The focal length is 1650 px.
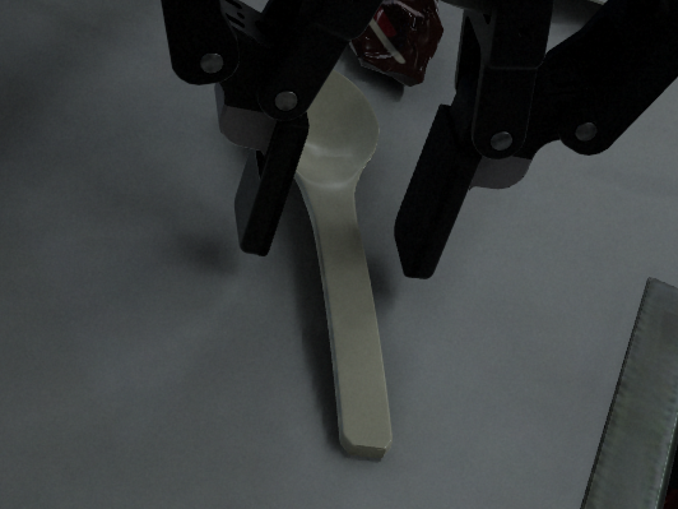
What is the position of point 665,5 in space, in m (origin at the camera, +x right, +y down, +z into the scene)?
(0.070, -0.053, 0.356)

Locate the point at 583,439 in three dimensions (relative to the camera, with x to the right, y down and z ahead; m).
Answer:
(0.056, 0.042, 0.376)

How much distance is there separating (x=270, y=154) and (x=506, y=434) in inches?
3.21

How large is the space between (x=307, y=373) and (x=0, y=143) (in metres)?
0.101

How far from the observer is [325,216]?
0.403 m

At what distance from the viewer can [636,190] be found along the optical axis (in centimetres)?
47.9

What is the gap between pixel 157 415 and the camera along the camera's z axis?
34.1cm

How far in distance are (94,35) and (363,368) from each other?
0.151m

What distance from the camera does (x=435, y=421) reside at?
0.366 metres

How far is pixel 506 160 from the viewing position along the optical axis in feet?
1.240

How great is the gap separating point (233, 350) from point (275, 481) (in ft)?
0.134

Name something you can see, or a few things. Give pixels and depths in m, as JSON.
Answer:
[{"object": "beige spoon", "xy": [334, 147], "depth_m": 0.444}]

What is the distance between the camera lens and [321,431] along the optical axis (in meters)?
0.352

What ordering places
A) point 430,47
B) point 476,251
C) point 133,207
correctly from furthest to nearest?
point 430,47
point 476,251
point 133,207

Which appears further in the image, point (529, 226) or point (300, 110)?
point (529, 226)

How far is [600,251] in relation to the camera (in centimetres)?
44.6

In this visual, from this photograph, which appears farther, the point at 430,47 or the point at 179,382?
the point at 430,47

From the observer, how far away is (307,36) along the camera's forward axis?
0.345 meters
